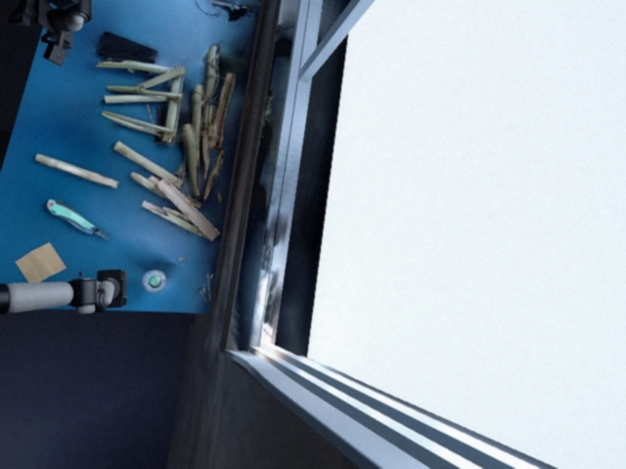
Looking through the camera, the green utility knife located at column 57, row 210 is about 1.27 meters away.
The segment joining the short bamboo cane located at column 137, row 178 and the green utility knife located at column 57, row 210 has a length of 0.24 meters.
The real-world distance between the thin beige sheet located at column 34, row 266 and the black phone located at column 140, row 52 is approximately 0.72 meters.
The depth of the short bamboo cane located at column 137, row 178 is 1.35 meters.
Relative to the camera, the black phone located at column 140, row 52 sits at a depth of 1.41 meters.
The estimated depth of the thin beige sheet located at column 34, row 266 from the camera is 1.26 meters.
The photo places the split bamboo cane located at column 172, row 217 at a depth of 1.38 meters.
The z-distance from the camera to point column 203, row 221 is 1.41 meters.
